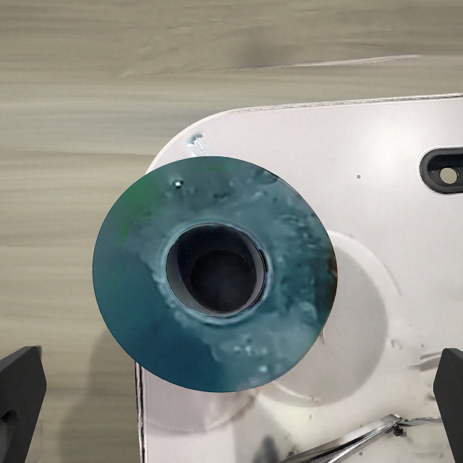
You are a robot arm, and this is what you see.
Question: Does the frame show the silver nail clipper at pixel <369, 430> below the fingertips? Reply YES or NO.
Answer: YES

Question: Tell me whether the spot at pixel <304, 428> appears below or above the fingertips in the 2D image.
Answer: Below

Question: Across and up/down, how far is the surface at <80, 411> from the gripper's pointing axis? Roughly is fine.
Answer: 6 inches to the left, 11 inches down

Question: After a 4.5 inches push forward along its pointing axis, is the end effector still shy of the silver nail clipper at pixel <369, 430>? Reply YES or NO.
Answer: NO

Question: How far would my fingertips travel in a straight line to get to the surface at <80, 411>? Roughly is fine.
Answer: 15 inches

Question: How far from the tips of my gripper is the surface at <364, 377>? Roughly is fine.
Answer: 5 inches

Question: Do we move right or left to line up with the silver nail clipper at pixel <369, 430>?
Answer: Right

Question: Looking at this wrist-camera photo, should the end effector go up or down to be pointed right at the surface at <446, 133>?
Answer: Up

